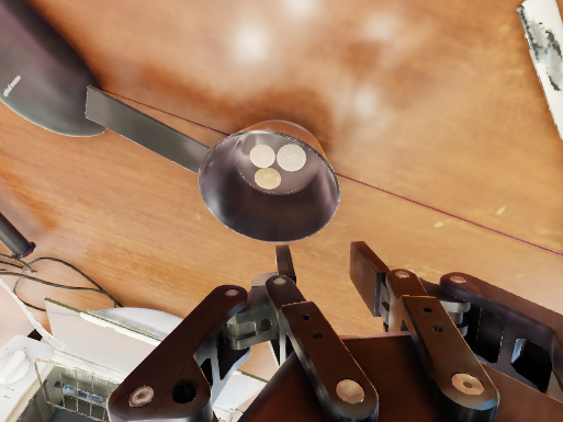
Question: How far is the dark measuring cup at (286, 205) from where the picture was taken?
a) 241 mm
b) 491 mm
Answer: a

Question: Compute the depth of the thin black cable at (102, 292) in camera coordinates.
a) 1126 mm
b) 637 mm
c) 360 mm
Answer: c

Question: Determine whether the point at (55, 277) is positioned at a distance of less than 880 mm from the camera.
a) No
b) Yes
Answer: b

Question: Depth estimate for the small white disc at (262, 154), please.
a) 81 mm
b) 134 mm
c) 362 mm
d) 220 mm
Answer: d

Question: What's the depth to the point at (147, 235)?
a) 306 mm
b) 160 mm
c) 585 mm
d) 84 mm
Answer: a

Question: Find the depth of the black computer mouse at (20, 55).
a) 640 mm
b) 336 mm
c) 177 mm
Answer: c

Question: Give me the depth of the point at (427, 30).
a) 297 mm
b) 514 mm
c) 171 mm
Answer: c

